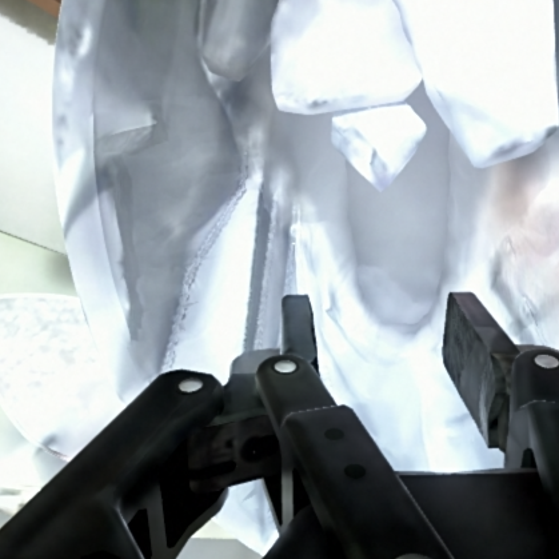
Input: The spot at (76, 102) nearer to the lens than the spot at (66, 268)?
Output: yes
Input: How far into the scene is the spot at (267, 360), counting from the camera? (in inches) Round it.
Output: 5 inches
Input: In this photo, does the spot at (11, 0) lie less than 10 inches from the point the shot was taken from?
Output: no
